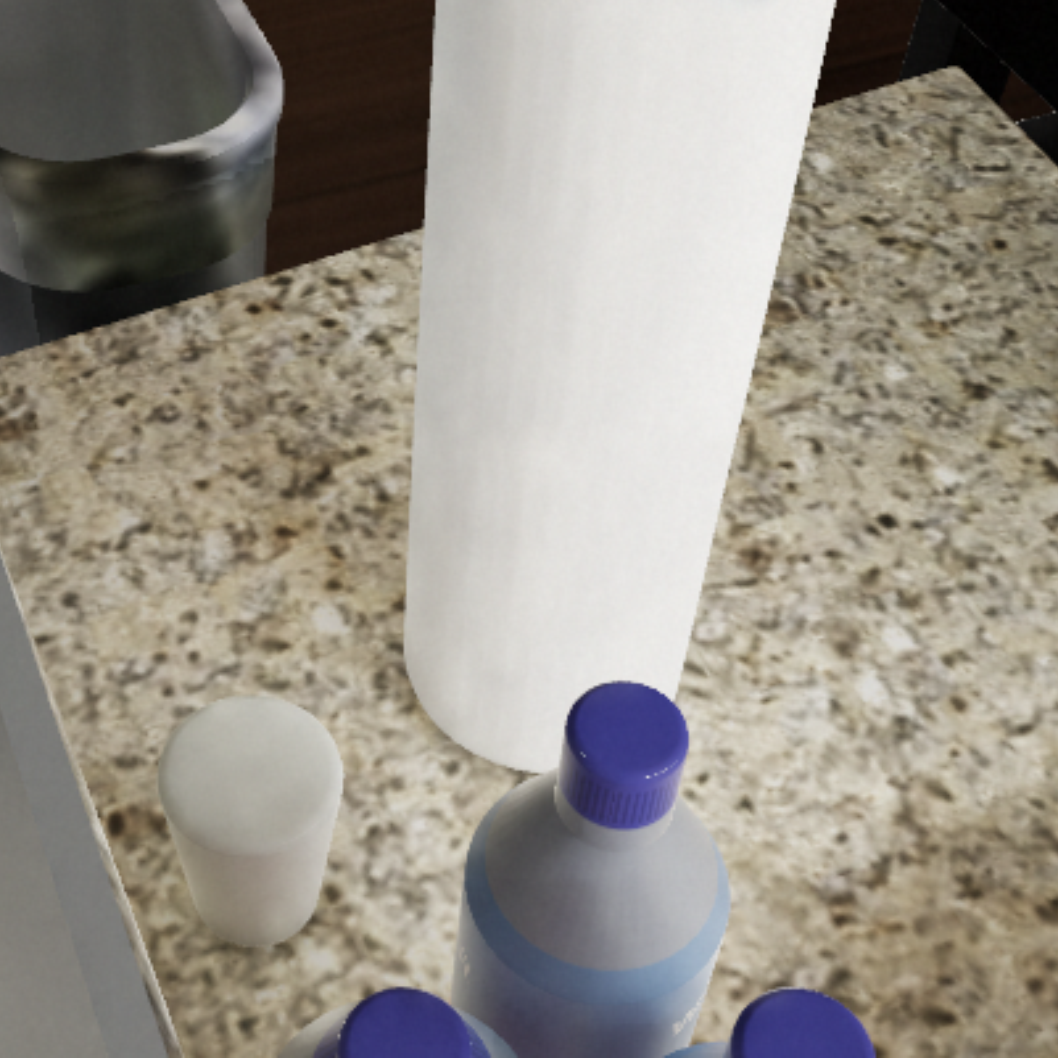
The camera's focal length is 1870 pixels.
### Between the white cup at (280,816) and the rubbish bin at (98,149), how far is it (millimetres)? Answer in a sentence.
The vector from the rubbish bin at (98,149) to the white cup at (280,816) has a length of 834 millimetres.

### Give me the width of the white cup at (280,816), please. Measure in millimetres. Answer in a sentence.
The span of the white cup at (280,816) from edge to edge is 48 millimetres.

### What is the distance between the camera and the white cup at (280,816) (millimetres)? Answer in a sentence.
The white cup at (280,816) has a depth from the camera of 480 millimetres.

